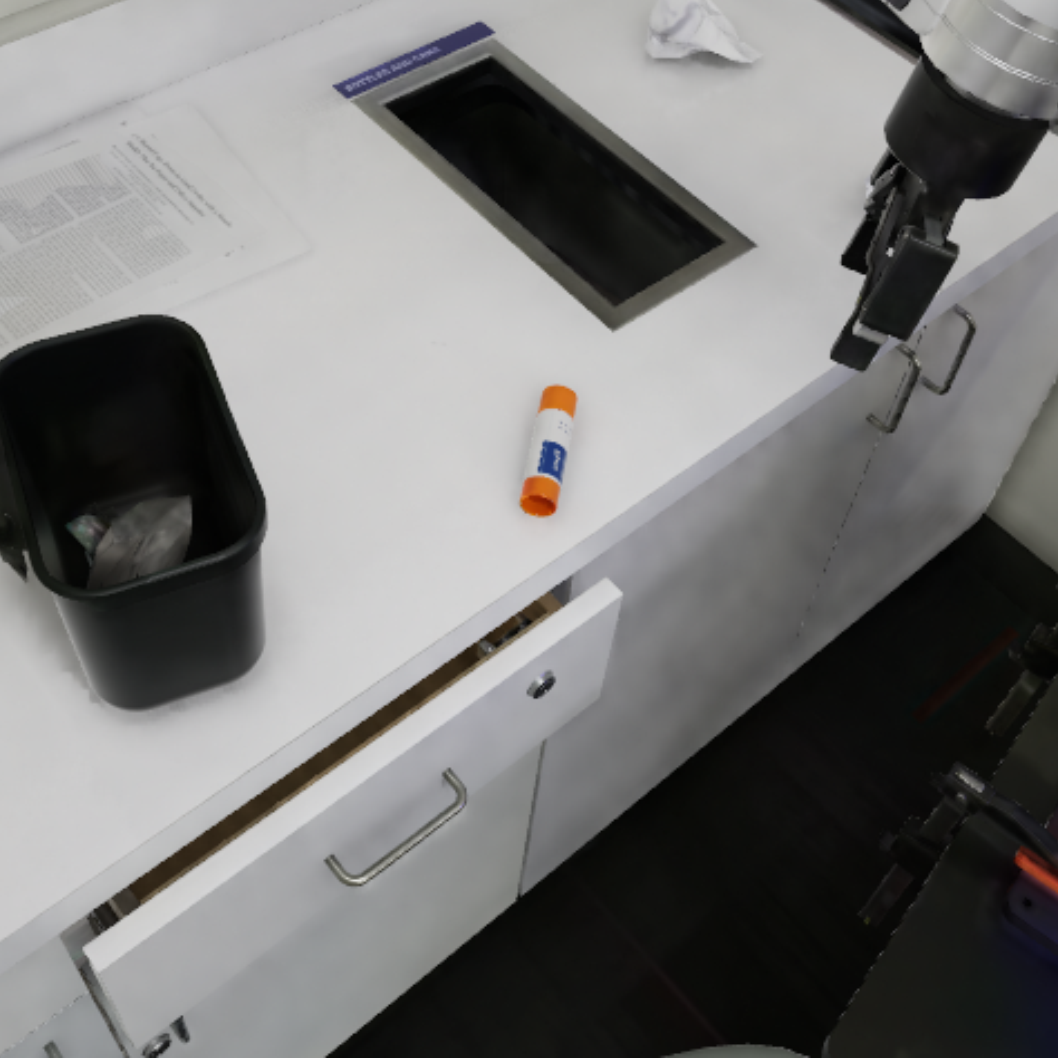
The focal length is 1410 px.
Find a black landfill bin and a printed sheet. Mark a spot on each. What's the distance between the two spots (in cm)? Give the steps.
Black landfill bin: pixel (123, 396), depth ≈ 89.8 cm
Printed sheet: pixel (213, 155), depth ≈ 120.5 cm
Gap across the image ≈ 21.1 cm
Depth gap = 120.5 - 89.8 = 30.7 cm
Distance = √(gap across the image² + depth gap²) = √(21.1² + 30.7²) = 37.3 cm
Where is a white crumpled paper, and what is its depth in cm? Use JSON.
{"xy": [672, 23], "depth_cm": 130.7}
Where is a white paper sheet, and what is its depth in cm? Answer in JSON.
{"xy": [177, 197], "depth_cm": 116.9}
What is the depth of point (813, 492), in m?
1.366
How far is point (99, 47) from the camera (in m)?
1.189
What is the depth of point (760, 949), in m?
1.677
